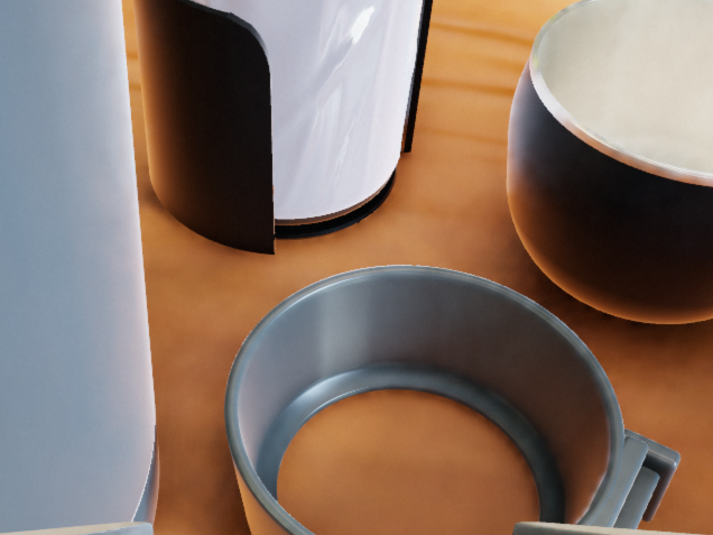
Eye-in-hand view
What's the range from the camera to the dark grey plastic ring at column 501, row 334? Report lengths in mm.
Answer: Maybe 242 millimeters.
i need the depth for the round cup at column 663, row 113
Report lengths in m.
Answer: The camera is 0.299 meters from the round cup at column 663, row 113.
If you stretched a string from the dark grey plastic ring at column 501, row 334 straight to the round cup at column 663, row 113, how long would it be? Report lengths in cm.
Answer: Approximately 9.4 centimeters.
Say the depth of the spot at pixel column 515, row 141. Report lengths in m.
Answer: Somewhere near 0.259 meters.
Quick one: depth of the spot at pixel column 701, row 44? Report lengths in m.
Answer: The camera is 0.284 meters from the spot at pixel column 701, row 44.
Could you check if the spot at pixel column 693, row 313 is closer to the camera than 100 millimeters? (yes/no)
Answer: no
